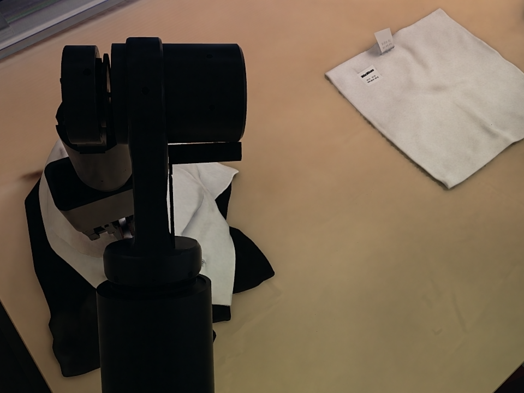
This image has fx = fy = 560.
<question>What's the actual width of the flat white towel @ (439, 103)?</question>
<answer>30.6 cm</answer>
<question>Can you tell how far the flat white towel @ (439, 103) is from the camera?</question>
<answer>98.4 cm</answer>
